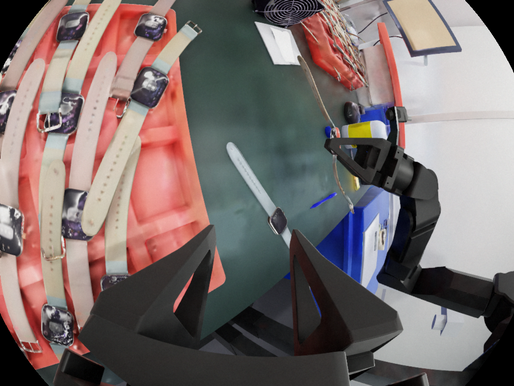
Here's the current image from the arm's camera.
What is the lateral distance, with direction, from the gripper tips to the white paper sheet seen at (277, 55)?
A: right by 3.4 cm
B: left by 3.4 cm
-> A
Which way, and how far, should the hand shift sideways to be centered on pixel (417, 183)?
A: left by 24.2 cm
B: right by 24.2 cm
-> B
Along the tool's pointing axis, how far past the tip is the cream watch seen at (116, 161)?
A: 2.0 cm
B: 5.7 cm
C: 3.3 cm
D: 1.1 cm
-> C
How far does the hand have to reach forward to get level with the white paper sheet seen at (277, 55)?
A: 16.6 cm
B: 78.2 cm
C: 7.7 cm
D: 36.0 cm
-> D
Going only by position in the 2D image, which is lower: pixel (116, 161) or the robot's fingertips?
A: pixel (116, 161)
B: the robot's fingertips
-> B
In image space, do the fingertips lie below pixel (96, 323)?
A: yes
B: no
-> B
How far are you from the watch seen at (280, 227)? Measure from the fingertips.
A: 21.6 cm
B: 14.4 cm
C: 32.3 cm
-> A
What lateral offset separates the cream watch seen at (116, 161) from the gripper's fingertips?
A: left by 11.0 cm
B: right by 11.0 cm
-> A
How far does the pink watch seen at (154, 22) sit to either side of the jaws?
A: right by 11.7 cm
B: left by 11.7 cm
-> B
